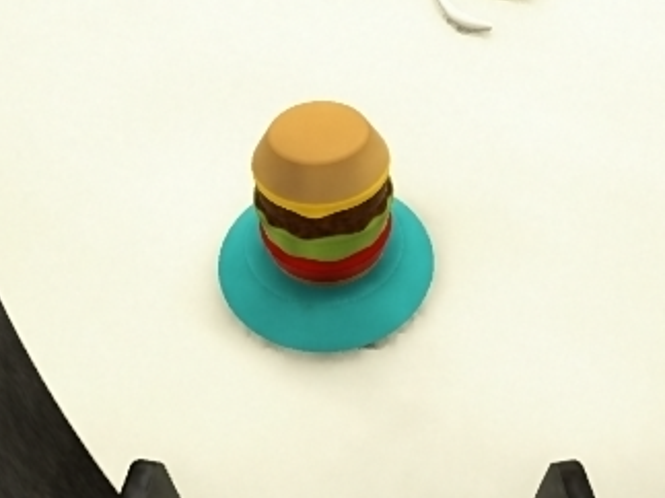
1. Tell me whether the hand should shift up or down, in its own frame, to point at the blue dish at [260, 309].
Down
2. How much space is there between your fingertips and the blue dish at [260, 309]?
9.3 centimeters
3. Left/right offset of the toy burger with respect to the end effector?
Left: 0.6 centimeters
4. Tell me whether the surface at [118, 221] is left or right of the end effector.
Left
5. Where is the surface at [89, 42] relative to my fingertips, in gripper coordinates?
Left: 23.8 centimeters; up: 6.5 centimeters; forward: 33.4 centimeters
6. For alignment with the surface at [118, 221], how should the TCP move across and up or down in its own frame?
Left: 12.3 centimeters; down: 1.0 centimeters
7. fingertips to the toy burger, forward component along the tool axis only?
7.1 centimeters
